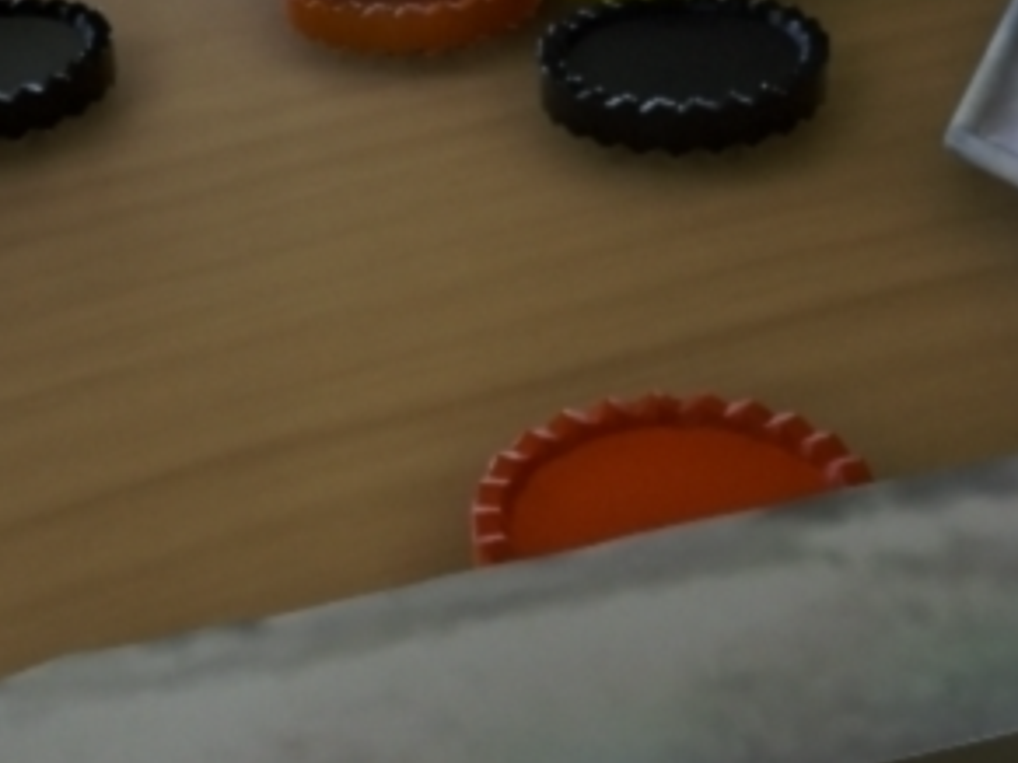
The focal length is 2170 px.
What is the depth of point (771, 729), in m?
0.132
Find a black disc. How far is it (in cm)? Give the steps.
Pixel: (669, 50)
Opposite edges: (539, 71), (828, 71)
Size in the image = 828 − 539 = 289 px
True size ≈ 3.1 cm
Distance = focal length × true size / size in the image = 2170 × 3.1 / 289 = 23.3 cm
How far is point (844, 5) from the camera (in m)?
0.261
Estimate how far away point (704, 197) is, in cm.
22.5
